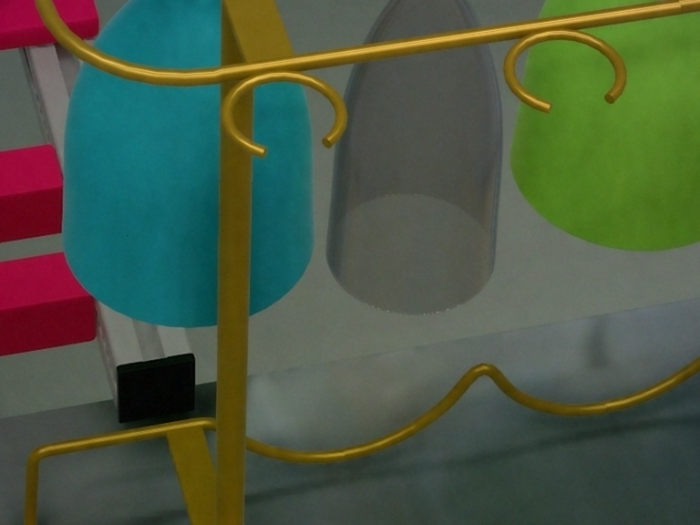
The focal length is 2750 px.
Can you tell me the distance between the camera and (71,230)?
878 mm

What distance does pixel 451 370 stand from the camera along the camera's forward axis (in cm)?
108.5

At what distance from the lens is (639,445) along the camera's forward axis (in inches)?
41.84

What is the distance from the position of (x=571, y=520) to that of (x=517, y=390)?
0.175ft

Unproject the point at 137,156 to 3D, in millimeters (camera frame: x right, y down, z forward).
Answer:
(-64, -32, 833)

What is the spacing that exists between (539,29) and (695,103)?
0.141 m

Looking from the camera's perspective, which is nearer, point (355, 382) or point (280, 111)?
point (280, 111)

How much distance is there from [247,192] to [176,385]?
0.248 meters

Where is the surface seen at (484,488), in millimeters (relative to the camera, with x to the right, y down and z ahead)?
(51, 86, 1045)

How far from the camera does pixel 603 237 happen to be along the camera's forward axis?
2.969ft

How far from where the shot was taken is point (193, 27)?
2.691 ft

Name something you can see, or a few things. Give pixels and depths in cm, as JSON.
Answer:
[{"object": "gold rack", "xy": [206, 491], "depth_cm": 97.8}]

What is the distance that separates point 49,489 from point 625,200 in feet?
0.885

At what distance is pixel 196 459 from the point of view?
0.987 m

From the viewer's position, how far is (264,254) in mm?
865

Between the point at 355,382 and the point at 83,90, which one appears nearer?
the point at 83,90

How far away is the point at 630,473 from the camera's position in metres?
1.053

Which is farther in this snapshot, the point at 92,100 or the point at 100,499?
the point at 100,499
